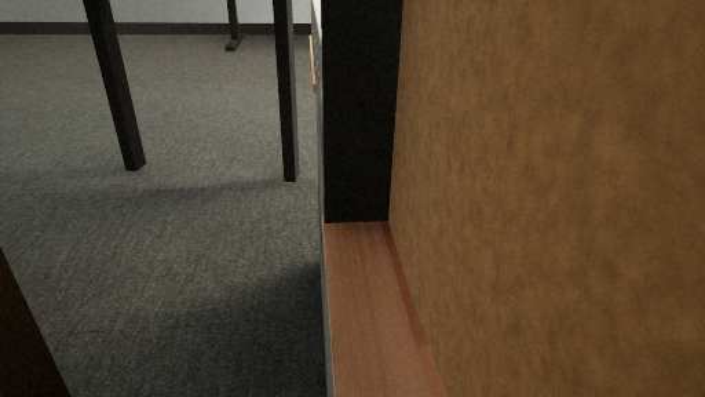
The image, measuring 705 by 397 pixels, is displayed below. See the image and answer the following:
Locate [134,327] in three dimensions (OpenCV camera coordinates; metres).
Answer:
(-0.441, 0.260, 0.896)

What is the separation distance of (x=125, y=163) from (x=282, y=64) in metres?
0.667

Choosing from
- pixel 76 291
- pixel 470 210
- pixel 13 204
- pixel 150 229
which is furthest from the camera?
pixel 13 204

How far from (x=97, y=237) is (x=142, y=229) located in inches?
4.35

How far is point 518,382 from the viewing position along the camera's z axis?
109 millimetres

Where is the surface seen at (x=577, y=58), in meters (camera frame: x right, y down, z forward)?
(0.041, -0.026, 0.081)

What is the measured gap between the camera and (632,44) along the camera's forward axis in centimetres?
6.8

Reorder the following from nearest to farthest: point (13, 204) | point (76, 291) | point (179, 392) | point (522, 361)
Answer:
point (522, 361), point (179, 392), point (76, 291), point (13, 204)

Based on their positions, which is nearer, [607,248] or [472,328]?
[607,248]

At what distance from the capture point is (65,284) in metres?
1.005

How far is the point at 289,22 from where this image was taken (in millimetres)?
1251

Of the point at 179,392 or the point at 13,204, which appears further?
the point at 13,204

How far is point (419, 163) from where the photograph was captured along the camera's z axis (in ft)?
0.633

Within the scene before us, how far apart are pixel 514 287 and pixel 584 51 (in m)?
0.057

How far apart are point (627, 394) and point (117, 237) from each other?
4.224 feet

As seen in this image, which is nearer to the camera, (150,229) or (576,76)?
(576,76)

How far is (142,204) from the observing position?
1324 mm

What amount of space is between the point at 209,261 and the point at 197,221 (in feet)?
0.663

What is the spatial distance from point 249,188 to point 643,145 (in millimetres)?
1413

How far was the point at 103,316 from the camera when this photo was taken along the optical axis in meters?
0.921

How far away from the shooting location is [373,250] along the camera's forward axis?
0.817ft

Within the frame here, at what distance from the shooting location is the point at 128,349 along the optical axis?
2.777 ft

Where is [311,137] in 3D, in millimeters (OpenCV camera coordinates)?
(-168, -253, 1830)
